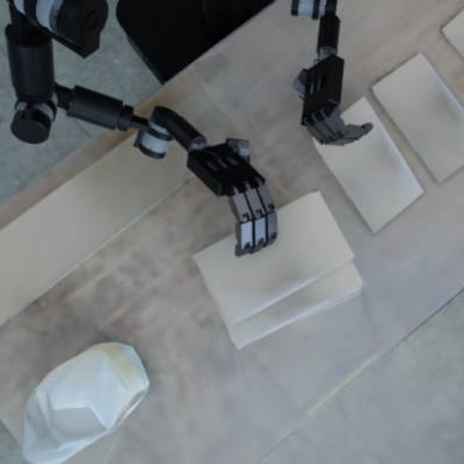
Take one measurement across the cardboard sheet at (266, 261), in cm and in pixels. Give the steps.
Physical size ≈ 30.9 cm
Opposite edges: (212, 291), (336, 223)
Apparent size = √((336 − 212)² + (291 − 223)²) = 141 px
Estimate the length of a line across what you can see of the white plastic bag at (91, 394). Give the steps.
Physical size ≈ 31.2 cm
Opposite edges: (23, 438), (141, 362)
Apparent size = √((141 − 23)² + (438 − 362)²) = 140 px
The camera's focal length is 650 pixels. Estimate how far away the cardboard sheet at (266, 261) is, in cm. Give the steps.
Depth = focal length × physical size ÷ apparent size = 650 × 30.9 ÷ 141 = 142.4 cm
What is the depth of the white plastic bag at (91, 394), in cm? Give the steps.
Depth = focal length × physical size ÷ apparent size = 650 × 31.2 ÷ 140 = 144.9 cm
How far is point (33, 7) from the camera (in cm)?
107.6
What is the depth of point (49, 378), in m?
1.47
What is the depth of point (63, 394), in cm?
138.1
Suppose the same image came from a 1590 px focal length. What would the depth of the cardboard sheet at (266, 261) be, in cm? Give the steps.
Depth = focal length × physical size ÷ apparent size = 1590 × 30.9 ÷ 141 = 348.4 cm
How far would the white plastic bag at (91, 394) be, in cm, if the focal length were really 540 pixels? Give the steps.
Depth = focal length × physical size ÷ apparent size = 540 × 31.2 ÷ 140 = 120.3 cm
